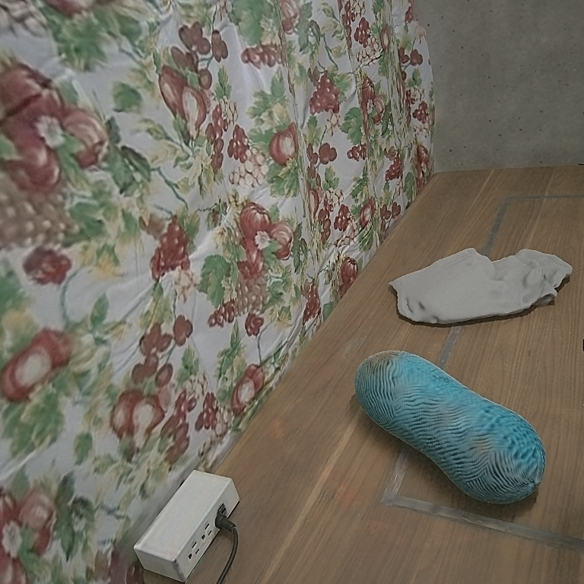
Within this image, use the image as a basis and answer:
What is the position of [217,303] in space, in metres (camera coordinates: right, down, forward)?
(-0.115, 0.017, 0.936)

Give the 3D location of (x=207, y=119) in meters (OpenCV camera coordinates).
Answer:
(-0.124, -0.255, 0.895)

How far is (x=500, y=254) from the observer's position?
4.376ft

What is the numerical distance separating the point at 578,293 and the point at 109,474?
2.917ft

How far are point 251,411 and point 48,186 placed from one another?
53.3 cm

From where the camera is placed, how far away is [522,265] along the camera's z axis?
1.172 meters

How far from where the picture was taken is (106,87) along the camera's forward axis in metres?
0.725

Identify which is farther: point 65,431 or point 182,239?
point 182,239

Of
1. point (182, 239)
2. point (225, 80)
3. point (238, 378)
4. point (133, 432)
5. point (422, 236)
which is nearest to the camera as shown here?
point (133, 432)

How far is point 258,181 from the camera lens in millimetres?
1027

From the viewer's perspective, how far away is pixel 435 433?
2.591 feet

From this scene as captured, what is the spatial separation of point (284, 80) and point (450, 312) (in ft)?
1.677

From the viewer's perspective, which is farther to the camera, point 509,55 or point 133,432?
point 509,55

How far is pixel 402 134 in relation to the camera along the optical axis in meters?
1.621

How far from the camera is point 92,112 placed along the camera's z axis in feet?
2.312

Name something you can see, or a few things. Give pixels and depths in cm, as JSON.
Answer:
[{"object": "white power outlet box", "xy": [202, 493], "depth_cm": 83.3}, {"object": "blue yarn", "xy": [447, 420], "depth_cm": 78.3}]

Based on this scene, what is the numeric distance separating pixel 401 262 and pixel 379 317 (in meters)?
0.233

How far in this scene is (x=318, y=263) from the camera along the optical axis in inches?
49.24
